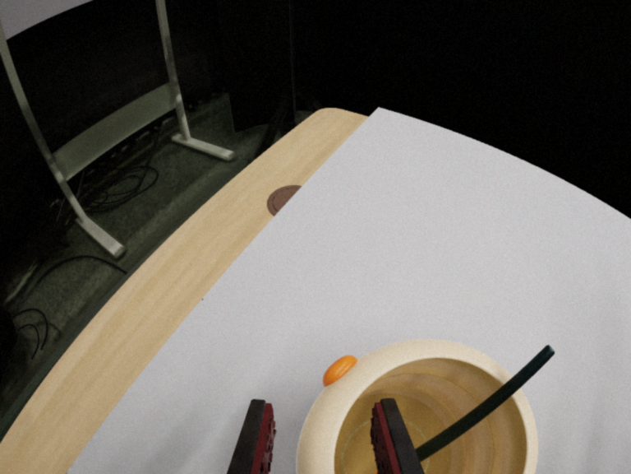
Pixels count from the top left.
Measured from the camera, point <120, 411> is 16.6 centimetres away.
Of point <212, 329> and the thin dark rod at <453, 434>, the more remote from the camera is point <212, 329>.
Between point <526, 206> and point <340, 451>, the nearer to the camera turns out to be point <340, 451>.
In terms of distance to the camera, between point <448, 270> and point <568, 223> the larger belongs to point <568, 223>.
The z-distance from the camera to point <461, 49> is 118.9 centimetres.
